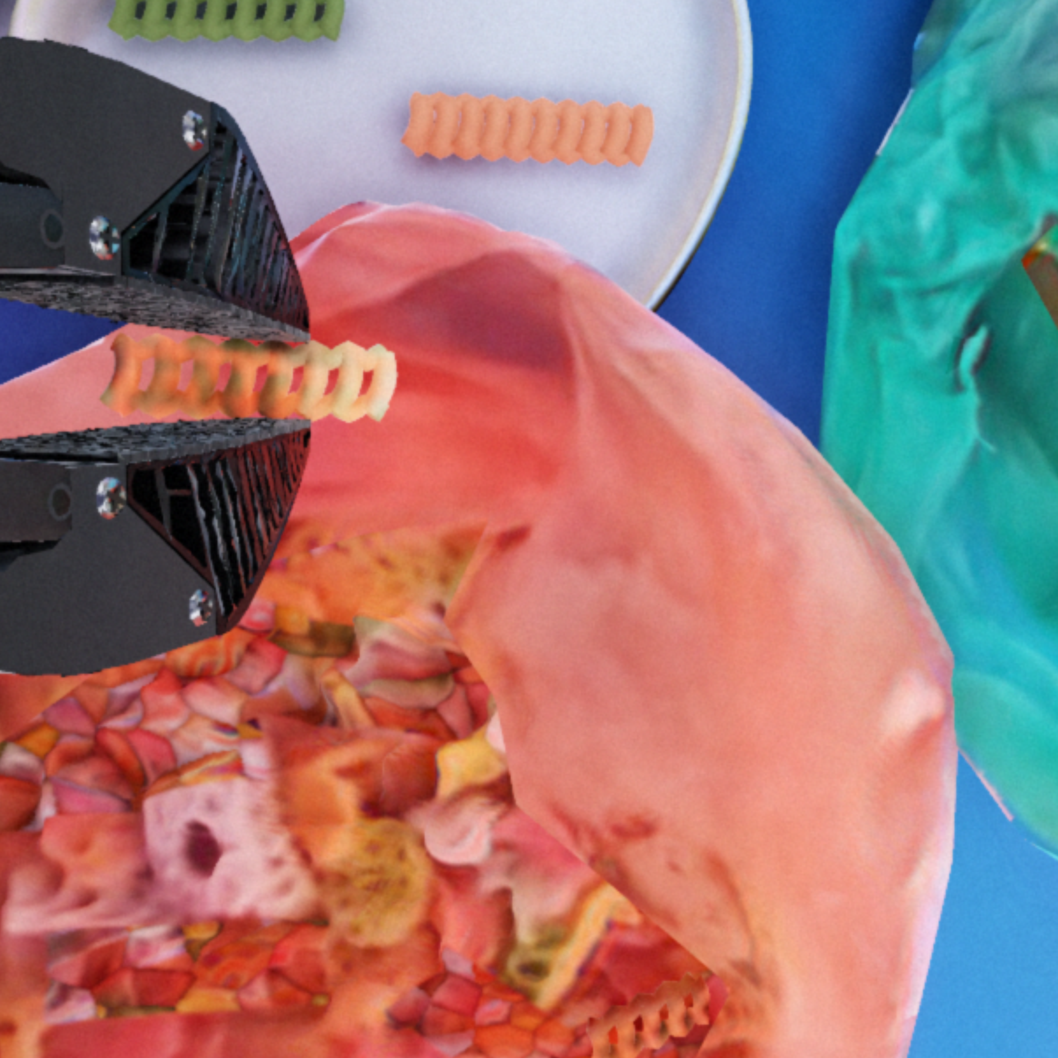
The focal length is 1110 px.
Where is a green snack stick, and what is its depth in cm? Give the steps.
Position in the image: (274, 14)
Edge pixels: (114, 10), (343, 10)
Span in pixels = 343 − 114 = 229 px
Physical span ≈ 4.9 cm
Distance from the camera = focal length × physical span ÷ span in pixels = 1110 × 4.9 ÷ 229 = 23.8 cm
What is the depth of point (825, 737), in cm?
19.9
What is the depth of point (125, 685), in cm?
25.2
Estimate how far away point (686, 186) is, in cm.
27.2
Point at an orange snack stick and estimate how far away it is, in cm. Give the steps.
Position in the image: (548, 142)
Edge pixels: (409, 123), (652, 135)
Span in pixels = √((652 − 409)² + (135 − 123)²) = 243 px
Physical span ≈ 5.7 cm
Distance from the camera = focal length × physical span ÷ span in pixels = 1110 × 5.7 ÷ 243 = 26.0 cm
